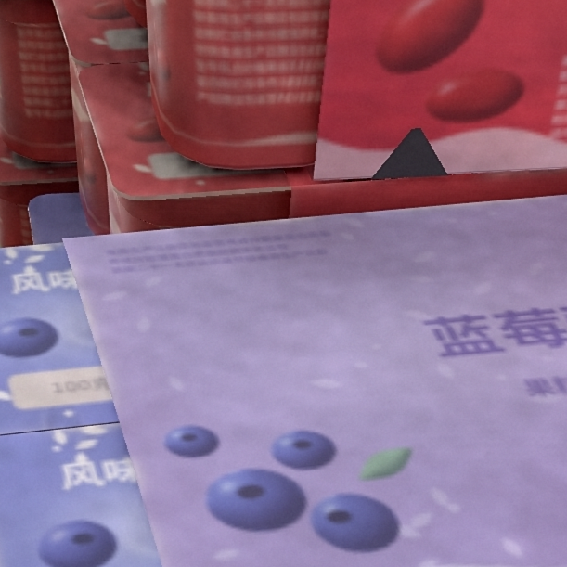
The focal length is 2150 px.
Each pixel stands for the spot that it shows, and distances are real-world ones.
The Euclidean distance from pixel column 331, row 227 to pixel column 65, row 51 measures 15.0cm.
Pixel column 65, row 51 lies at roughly 58.7cm from the camera.
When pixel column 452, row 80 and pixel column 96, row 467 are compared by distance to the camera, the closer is pixel column 96, row 467.
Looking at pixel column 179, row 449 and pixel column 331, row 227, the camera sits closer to pixel column 179, row 449.
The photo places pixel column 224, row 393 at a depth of 41.1cm.
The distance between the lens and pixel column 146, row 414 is 40.4cm.
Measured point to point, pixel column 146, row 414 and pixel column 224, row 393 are 1.6cm apart.
